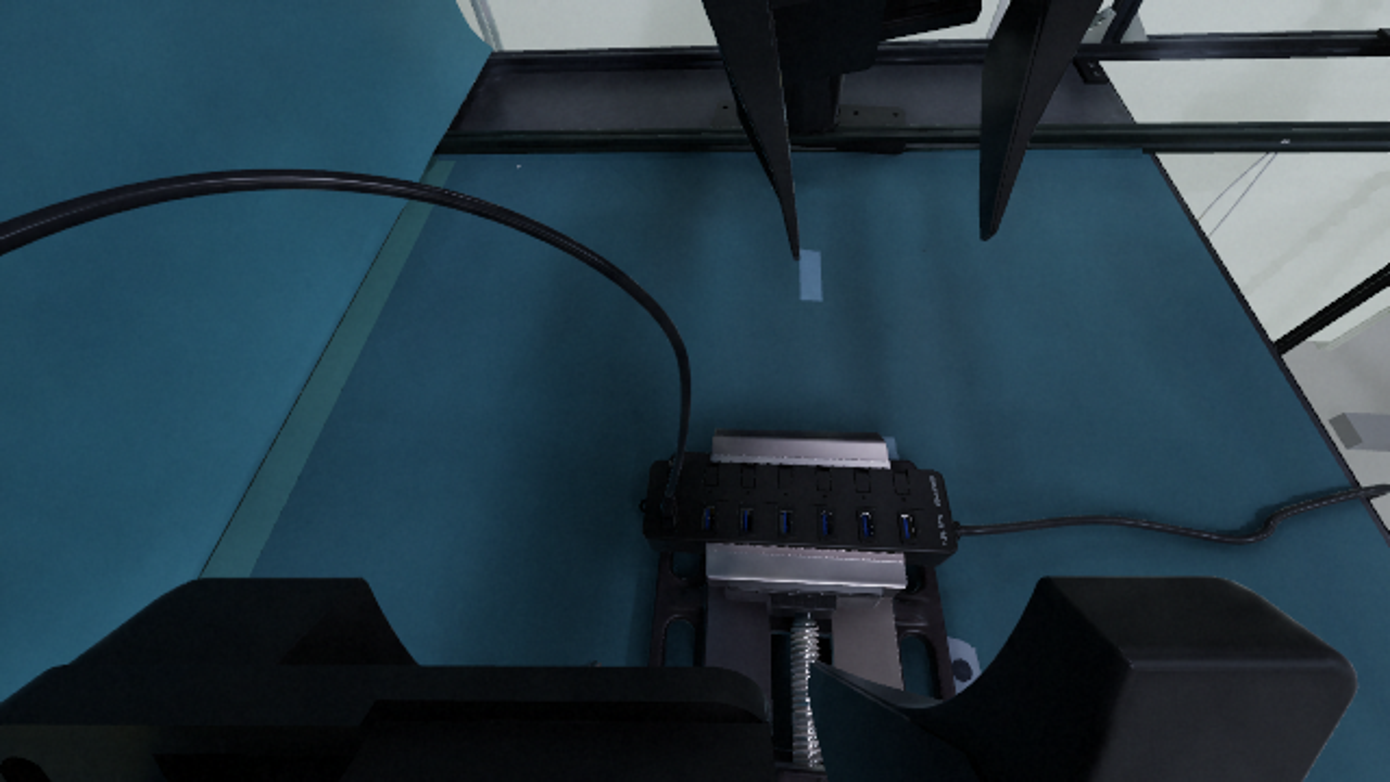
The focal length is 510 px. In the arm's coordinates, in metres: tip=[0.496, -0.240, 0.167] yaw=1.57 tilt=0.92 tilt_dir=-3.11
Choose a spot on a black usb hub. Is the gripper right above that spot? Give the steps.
Black usb hub: pixel (748, 505)
Going straight down, the gripper lands at: (715, 690)
Offset right in the image ≈ 0.020 m
Offset up in the image ≈ 0.087 m
Image right, in the arm's axes = (cos(yaw), sin(yaw)) = (cos(1.57), sin(1.57)) = (0.001, 1.000)
Image up, in the arm's axes = (-sin(yaw), cos(yaw)) = (-1.000, 0.001)
Move = offset right × image right + offset up × image up = 0.020 × (0.001, 1.000) + 0.087 × (-1.000, 0.001) = (-0.087, 0.020) m
Target = tip + move = (0.496, -0.240) + (-0.087, 0.020) = (0.409, -0.220) m
Length of the move = √((-0.087)² + 0.020²) = 0.089 m
Lined up (within 0.02 m)? 0.089 ≥ 0.02, so no
